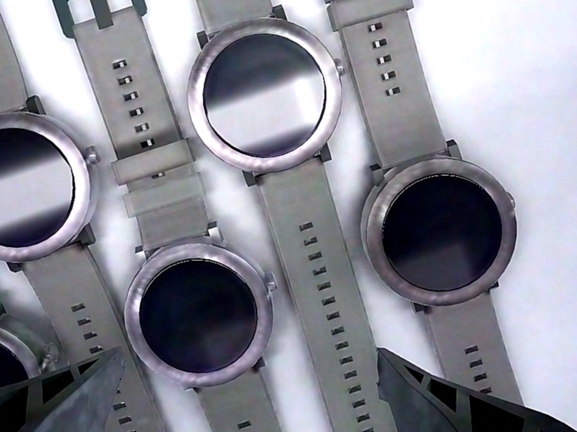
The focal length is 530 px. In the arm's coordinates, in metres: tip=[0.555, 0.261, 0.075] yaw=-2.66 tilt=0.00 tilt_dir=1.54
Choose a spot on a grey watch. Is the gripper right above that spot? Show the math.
Grey watch: pixel (194, 339)
Spot straight below the gripper: (254, 299)
Offset right in the picture ≈ -0.018 m
Offset up in the picture ≈ -0.013 m
Picture right, in the arm's axes = (cos(yaw), sin(yaw)) = (cos(-2.66), sin(-2.66)) = (-0.886, -0.463)
Picture up, in the arm's axes = (-sin(yaw), cos(yaw)) = (0.463, -0.886)
Move = offset right * picture right + offset up * picture up = -0.018 * (-0.886, -0.463) + (-0.013) * (0.463, -0.886) = (0.010, 0.020) m
Goal = tip + move = (0.555, 0.261) + (0.010, 0.020) = (0.565, 0.281) m
Distance to move = sqrt(0.010^2 + 0.020^2) = 0.022 m
Lined up (within 0.02 m)? 0.022 >= 0.02, so no
